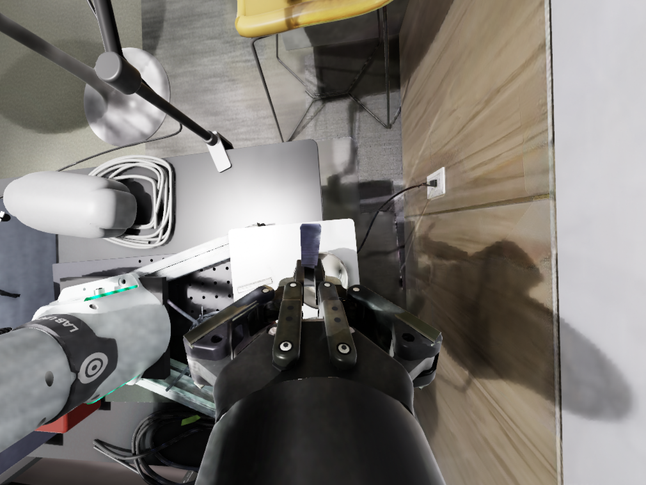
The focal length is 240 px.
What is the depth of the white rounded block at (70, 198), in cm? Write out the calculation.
Physical size ~ 10.5 cm
Edge pixels: (66, 235), (73, 173)
Apparent size = sqrt((73 - 66)**2 + (235 - 173)**2) = 62 px
Distance = focal length * physical size / apparent size = 240 * 10.5 / 62 = 40.6 cm
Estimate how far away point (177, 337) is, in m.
0.456
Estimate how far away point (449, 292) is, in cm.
74.7
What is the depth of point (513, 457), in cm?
48.0
